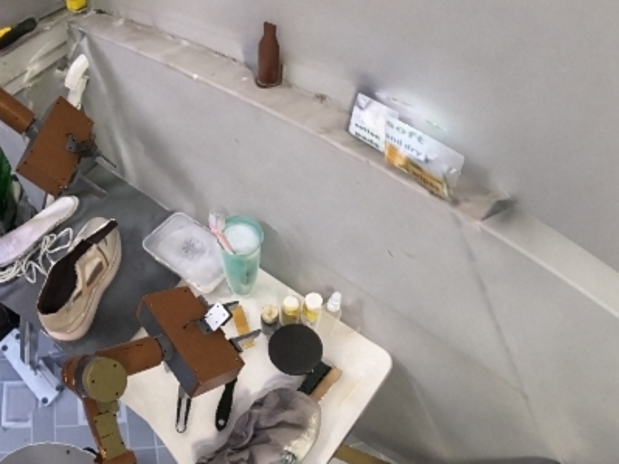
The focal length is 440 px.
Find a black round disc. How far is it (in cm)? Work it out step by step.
Position in the image: (284, 349)
Endpoints: (268, 349), (322, 349)
Size in the image = 322 - 268 = 54 px
Actual size ≈ 9.6 cm
Distance = focal length × actual size / size in the image = 440 × 9.6 / 54 = 78.2 cm
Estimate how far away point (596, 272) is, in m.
0.435
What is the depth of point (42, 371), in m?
1.419
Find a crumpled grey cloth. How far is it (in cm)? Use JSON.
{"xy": [262, 441], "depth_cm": 62.6}
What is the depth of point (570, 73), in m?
0.333
